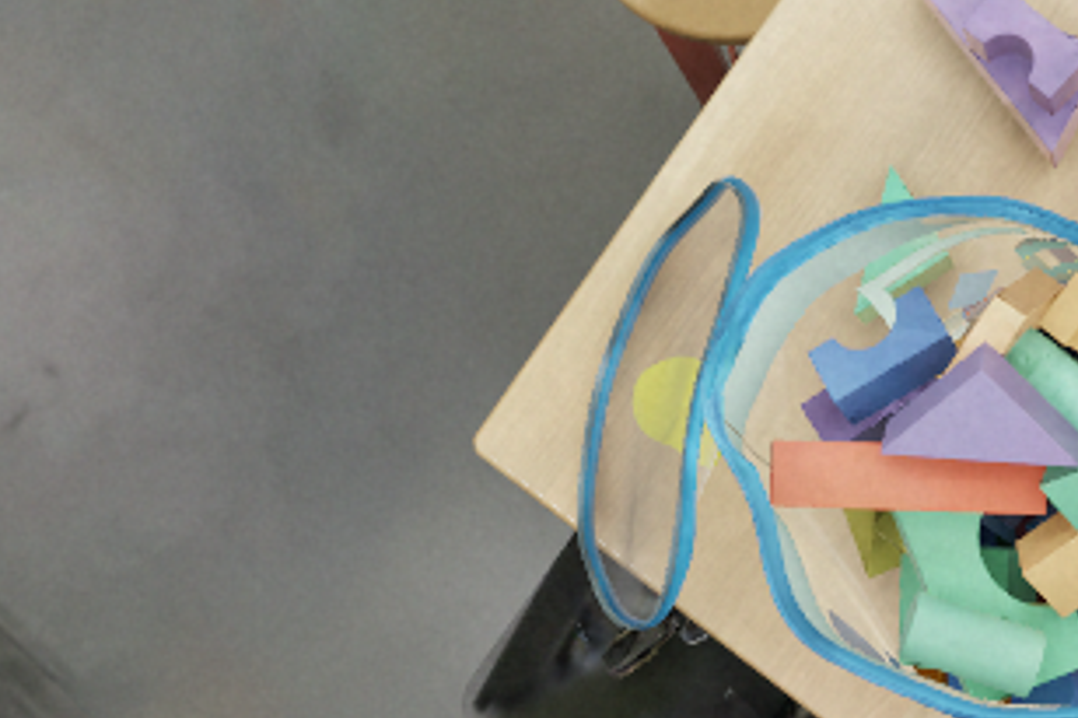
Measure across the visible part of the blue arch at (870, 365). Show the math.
Actual size ≈ 7.5 cm
Opposite edges: (826, 392), (942, 322)
Apparent size = √((942 − 826)² + (392 − 322)²) = 135 px
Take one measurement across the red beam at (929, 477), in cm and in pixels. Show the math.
Actual size ≈ 14.5 cm
Opposite edges: (770, 472), (1039, 481)
Apparent size = √((1039 − 770)² + (481 − 472)²) = 269 px
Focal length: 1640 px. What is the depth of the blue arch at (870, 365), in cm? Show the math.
Distance from the camera = focal length × actual size / apparent size = 1640 × 7.5 / 135 = 91.1 cm
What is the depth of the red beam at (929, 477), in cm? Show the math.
Distance from the camera = focal length × actual size / apparent size = 1640 × 14.5 / 269 = 88.4 cm
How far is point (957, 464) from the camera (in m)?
0.887
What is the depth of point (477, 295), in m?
2.286
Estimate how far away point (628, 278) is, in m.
1.156
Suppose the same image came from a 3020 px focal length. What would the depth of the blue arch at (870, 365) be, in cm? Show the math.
Distance from the camera = focal length × actual size / apparent size = 3020 × 7.5 / 135 = 167.8 cm
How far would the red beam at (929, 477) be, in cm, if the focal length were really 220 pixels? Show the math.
Distance from the camera = focal length × actual size / apparent size = 220 × 14.5 / 269 = 11.9 cm
